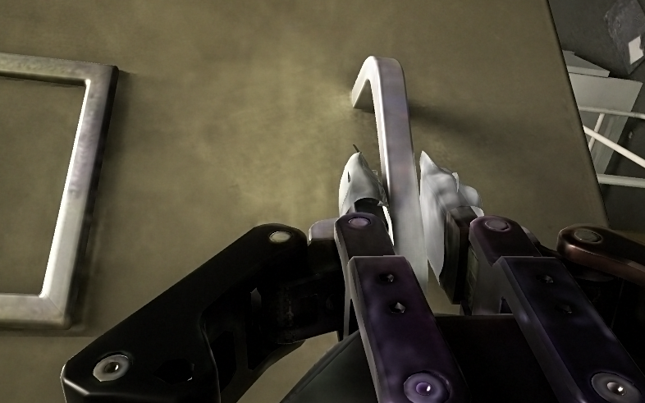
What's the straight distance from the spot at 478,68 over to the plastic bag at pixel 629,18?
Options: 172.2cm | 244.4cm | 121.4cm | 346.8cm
172.2cm
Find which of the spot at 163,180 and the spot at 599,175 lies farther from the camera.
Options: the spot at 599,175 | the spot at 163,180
the spot at 599,175
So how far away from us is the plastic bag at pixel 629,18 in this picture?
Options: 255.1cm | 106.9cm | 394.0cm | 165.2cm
165.2cm
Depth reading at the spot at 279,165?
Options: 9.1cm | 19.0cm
19.0cm
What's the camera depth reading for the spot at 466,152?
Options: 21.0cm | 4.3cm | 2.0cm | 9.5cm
21.0cm
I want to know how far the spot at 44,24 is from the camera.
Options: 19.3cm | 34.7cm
19.3cm
